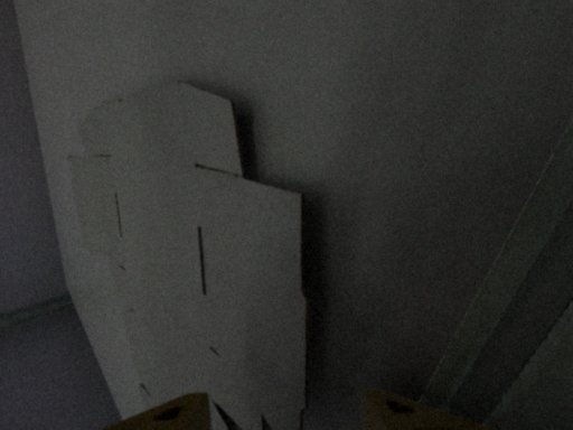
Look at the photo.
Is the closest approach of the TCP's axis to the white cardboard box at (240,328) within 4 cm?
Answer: yes
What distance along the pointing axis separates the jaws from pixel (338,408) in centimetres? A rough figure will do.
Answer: roughly 2 cm
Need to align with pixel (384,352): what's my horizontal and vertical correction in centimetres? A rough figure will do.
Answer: 3 cm to the right, 1 cm up
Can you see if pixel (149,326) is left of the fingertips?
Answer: yes
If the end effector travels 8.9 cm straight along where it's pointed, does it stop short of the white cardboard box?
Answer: no
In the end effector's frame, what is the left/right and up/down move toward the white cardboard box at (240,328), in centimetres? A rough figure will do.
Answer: 2 cm to the left, 1 cm down
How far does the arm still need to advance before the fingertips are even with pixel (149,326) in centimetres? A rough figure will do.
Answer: roughly 15 cm
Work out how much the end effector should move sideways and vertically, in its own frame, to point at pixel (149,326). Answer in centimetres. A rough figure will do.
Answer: 11 cm to the left, 8 cm down
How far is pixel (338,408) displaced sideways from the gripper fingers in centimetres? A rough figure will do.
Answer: 2 cm to the right
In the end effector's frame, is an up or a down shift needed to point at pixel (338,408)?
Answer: down
